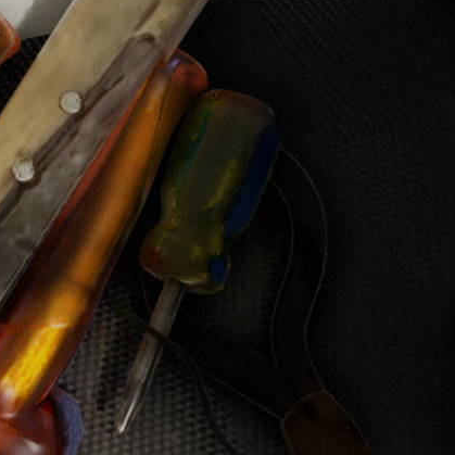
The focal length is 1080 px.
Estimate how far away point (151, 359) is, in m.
0.225
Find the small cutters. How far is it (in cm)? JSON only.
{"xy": [330, 435], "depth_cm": 22.4}
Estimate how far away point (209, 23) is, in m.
0.279
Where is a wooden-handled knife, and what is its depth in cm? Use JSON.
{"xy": [73, 81], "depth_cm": 23.9}
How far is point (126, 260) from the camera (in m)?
0.252
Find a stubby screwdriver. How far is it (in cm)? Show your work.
Pixel: (223, 121)
Opposite edges: (160, 197), (243, 230)
Apparent span = √((243 - 160)² + (230 - 197)²) = 89 px
Real span ≈ 1.9 cm
Depth = focal length × real span / apparent span = 1080 × 1.9 / 89 = 23.1 cm
